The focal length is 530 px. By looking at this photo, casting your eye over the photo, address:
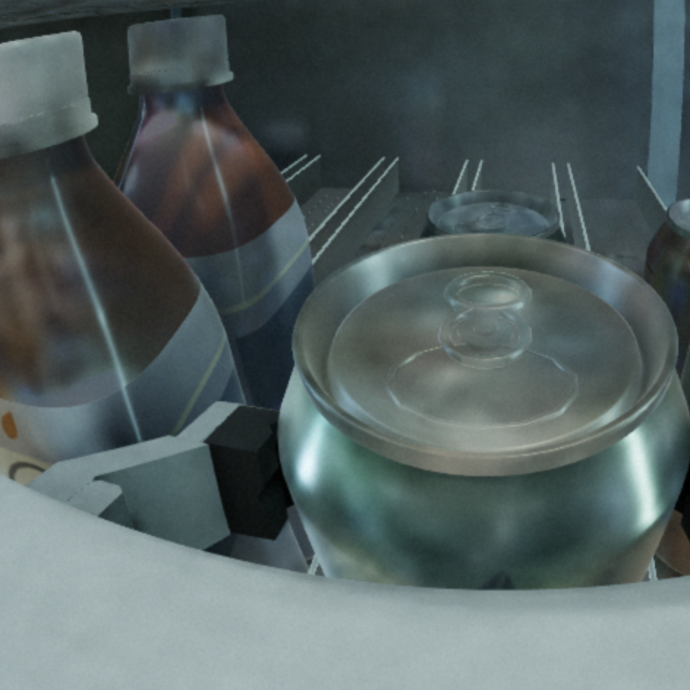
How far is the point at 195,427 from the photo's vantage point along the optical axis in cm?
8.8

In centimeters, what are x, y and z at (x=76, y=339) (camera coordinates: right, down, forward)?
(-4.8, 0.2, 9.0)

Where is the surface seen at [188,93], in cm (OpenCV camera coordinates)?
(-4.6, -6.4, 13.1)

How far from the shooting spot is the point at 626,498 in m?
0.06

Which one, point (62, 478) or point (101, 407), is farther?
point (101, 407)

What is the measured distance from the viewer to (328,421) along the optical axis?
64 millimetres

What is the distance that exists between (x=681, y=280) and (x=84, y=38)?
1.885 feet

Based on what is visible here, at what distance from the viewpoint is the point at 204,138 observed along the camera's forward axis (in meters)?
0.14

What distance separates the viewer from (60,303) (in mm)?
89

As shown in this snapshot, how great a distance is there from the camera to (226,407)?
9.5 centimetres

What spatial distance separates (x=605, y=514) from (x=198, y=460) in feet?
0.19

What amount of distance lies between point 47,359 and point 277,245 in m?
0.08

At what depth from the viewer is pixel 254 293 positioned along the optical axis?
14.7 cm

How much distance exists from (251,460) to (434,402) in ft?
0.10

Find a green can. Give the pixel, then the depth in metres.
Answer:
(469, 381), 0.068 metres

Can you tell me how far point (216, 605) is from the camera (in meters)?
0.04

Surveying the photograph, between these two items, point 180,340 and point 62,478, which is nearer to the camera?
point 62,478

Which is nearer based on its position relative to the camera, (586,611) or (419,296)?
(586,611)
